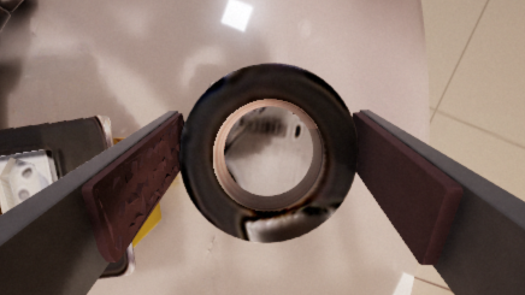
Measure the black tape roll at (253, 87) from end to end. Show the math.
Physical size ≈ 6.4 cm
Edge pixels: (269, 62), (269, 243)
Size in pixels = 243 - 62 = 181 px
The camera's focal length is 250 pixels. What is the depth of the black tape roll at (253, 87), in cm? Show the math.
Depth = focal length · physical size / size in pixels = 250 · 6.4 / 181 = 8.8 cm
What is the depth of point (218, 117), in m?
0.087
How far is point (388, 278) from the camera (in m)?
0.163
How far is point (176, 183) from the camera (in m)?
0.159
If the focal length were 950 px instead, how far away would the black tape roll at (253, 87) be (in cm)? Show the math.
Depth = focal length · physical size / size in pixels = 950 · 6.4 / 181 = 33.6 cm
